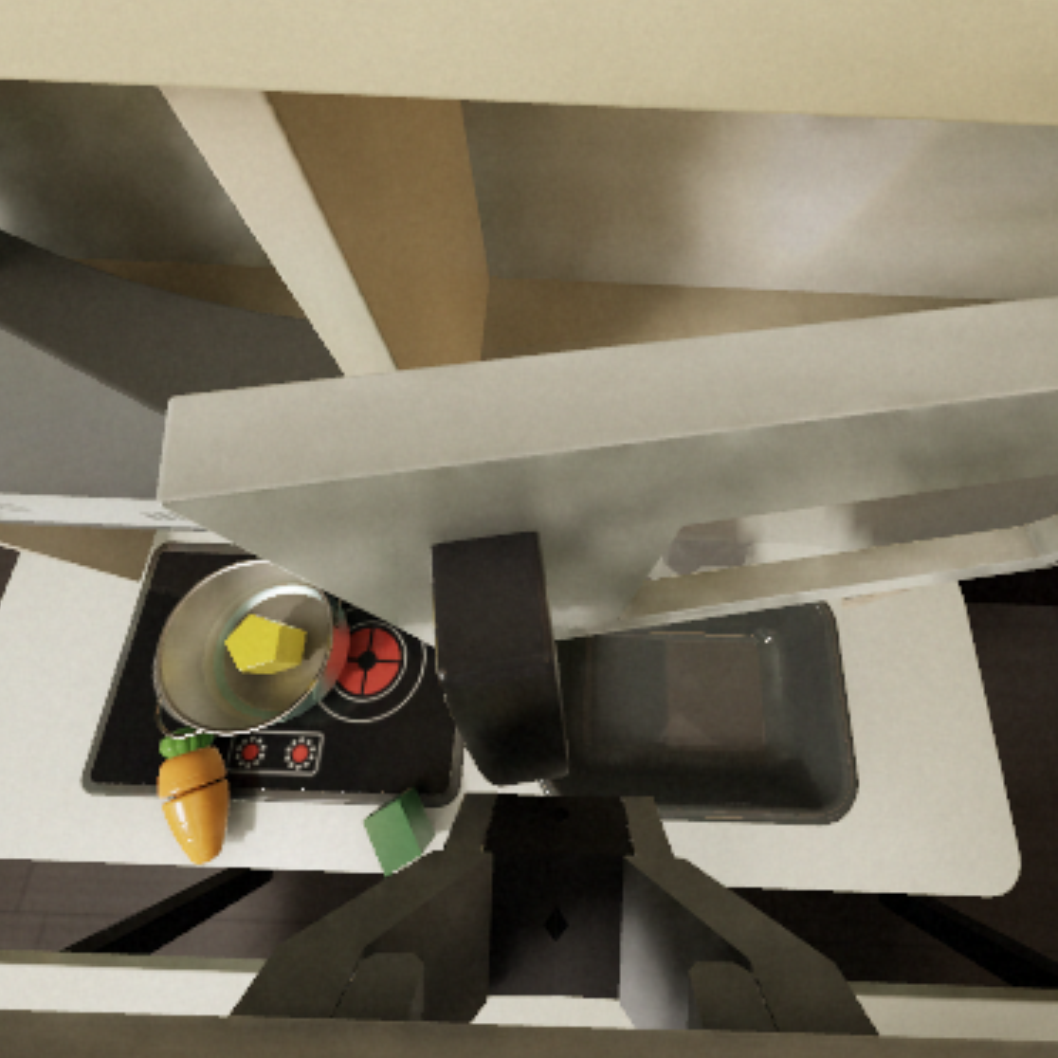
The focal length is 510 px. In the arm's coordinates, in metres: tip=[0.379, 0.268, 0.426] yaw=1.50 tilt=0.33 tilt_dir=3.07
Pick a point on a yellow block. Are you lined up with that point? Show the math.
Yellow block: at (277, 652)
Spot straight below the gripper: (558, 730)
Gap right in the image ≈ -0.204 m
Gap up in the image ≈ 0.048 m
Image right, in the arm's axes = (cos(yaw), sin(yaw)) = (cos(1.50), sin(1.50)) = (0.071, 0.997)
Image up, in the arm's axes = (-sin(yaw), cos(yaw)) = (-0.997, 0.071)
Move = gap right × image right + gap up × image up = -0.204 × (0.071, 0.997) + 0.048 × (-0.997, 0.071) = (-0.062, -0.200) m
Target = tip + move = (0.379, 0.268) + (-0.062, -0.200) = (0.317, 0.068) m
Distance to move = √((-0.062)² + (-0.200)²) = 0.209 m
Lined up (within 0.02 m)? 0.209 ≥ 0.02, so no
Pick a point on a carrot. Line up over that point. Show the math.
Carrot: at (200, 809)
Spot straight below the gripper: (558, 730)
Gap right in the image ≈ -0.237 m
Gap up in the image ≈ -0.054 m
Image right, in the arm's axes = (cos(yaw), sin(yaw)) = (cos(1.50), sin(1.50)) = (0.071, 0.997)
Image up, in the arm's axes = (-sin(yaw), cos(yaw)) = (-0.997, 0.071)
Move = gap right × image right + gap up × image up = -0.237 × (0.071, 0.997) + (-0.054) × (-0.997, 0.071) = (0.037, -0.240) m
Target = tip + move = (0.379, 0.268) + (0.037, -0.240) = (0.416, 0.028) m
Distance to move = √(0.037² + (-0.240)²) = 0.243 m
Lined up to begin with (within 0.02 m)? 0.243 ≥ 0.02, so no
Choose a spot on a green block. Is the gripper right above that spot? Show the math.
Green block: at (393, 848)
Spot straight below the gripper: (558, 730)
Gap right in the image ≈ -0.105 m
Gap up in the image ≈ -0.073 m
Image right, in the arm's axes = (cos(yaw), sin(yaw)) = (cos(1.50), sin(1.50)) = (0.071, 0.997)
Image up, in the arm's axes = (-sin(yaw), cos(yaw)) = (-0.997, 0.071)
Move = gap right × image right + gap up × image up = -0.105 × (0.071, 0.997) + (-0.073) × (-0.997, 0.071) = (0.065, -0.110) m
Target = tip + move = (0.379, 0.268) + (0.065, -0.110) = (0.444, 0.158) m
Distance to move = √(0.065² + (-0.110)²) = 0.128 m
Lined up (within 0.02 m)? 0.128 ≥ 0.02, so no
